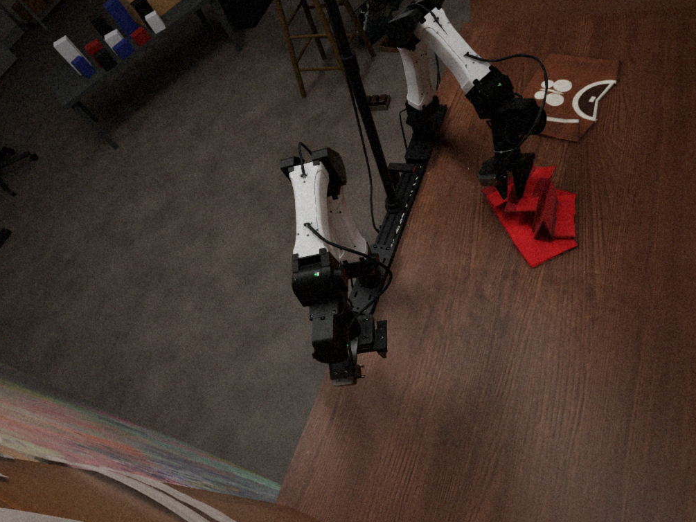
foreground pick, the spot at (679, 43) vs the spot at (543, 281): the spot at (543, 281)
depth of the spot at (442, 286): 1140 mm
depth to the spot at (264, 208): 2568 mm
